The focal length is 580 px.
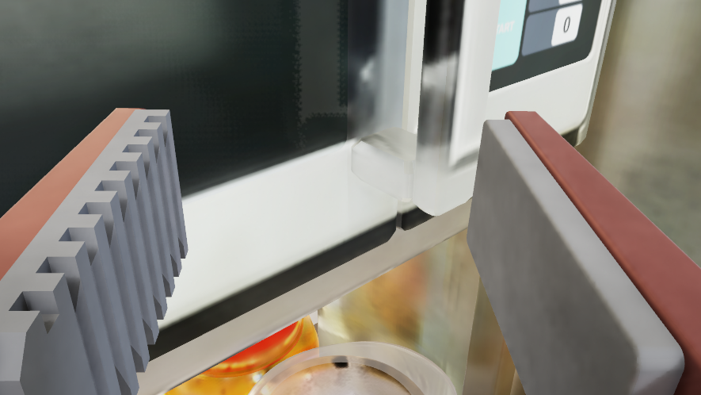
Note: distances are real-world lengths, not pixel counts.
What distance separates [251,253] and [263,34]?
0.056 metres

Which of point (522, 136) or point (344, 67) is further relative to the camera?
point (344, 67)

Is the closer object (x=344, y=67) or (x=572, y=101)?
(x=344, y=67)

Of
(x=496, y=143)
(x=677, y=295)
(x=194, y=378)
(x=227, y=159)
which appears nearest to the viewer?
(x=677, y=295)

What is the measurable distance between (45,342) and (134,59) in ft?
0.279

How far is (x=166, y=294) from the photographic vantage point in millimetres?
69

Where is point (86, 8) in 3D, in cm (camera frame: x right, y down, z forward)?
(-4.7, -3.4, 10.2)

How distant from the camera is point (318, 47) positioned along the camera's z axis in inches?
5.52

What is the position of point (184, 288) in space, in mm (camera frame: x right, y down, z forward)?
(-41, 22, 141)

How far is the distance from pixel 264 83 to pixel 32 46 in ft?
0.161

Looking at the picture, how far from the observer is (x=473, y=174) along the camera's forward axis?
148mm

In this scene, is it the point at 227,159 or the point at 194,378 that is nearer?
the point at 227,159

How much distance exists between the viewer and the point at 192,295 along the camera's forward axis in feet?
0.471

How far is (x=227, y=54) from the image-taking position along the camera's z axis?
0.408 ft

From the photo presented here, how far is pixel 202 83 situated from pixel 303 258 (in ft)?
0.204

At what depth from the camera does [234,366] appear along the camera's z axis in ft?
1.611

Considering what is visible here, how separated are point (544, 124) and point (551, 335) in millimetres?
28

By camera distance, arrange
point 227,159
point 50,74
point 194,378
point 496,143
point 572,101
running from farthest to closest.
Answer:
point 194,378, point 572,101, point 227,159, point 50,74, point 496,143

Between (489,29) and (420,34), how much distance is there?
0.121 ft

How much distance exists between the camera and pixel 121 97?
0.113 m

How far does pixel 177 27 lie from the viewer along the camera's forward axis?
115 millimetres

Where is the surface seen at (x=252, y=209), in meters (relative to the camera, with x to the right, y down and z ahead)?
(-0.025, 0.003, 0.146)

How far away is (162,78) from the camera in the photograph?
11.7 cm
